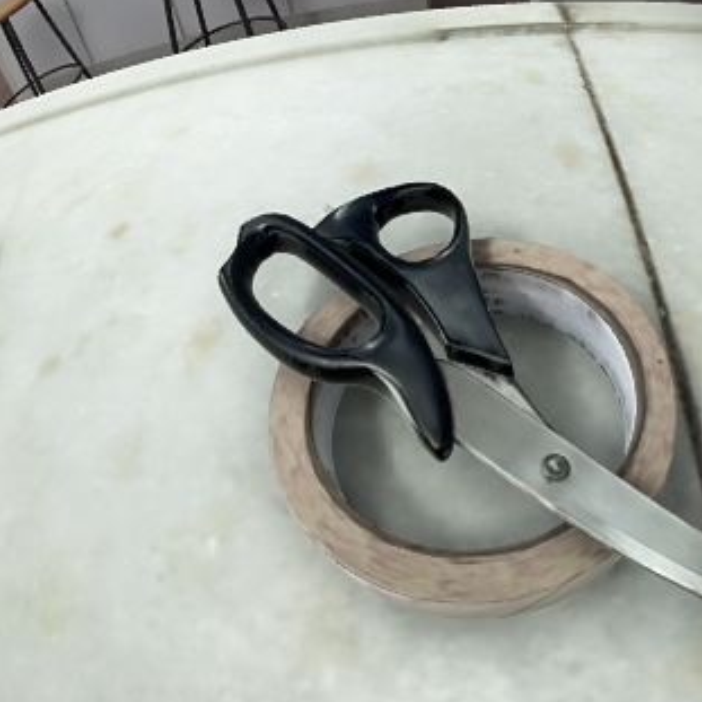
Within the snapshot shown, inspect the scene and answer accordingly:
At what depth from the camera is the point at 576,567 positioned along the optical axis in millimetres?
108

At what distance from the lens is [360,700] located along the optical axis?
0.122 m

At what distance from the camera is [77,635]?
14.7 cm

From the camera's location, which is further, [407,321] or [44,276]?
[44,276]

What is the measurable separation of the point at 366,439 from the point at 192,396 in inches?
2.26

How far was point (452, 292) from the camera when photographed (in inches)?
5.58

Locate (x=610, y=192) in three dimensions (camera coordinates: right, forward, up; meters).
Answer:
(0.087, 0.191, 0.055)

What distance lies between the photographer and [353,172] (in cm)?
22.6

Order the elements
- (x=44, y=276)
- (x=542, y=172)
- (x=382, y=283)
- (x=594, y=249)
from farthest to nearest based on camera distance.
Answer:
(x=44, y=276)
(x=542, y=172)
(x=594, y=249)
(x=382, y=283)

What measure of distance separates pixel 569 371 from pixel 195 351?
11.4cm

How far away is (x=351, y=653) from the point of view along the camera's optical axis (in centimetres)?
12.9

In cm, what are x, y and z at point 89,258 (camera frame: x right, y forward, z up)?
(-10.8, 23.7, 3.6)

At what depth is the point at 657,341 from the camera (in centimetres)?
13.2

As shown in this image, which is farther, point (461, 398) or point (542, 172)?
point (542, 172)

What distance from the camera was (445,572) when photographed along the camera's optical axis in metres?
0.115

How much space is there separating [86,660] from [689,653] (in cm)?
14.9

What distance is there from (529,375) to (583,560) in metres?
0.061

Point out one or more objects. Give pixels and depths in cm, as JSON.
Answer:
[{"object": "beige tape roll", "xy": [328, 515], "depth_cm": 12.8}, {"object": "black-handled scissors", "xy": [497, 427], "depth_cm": 12.2}]
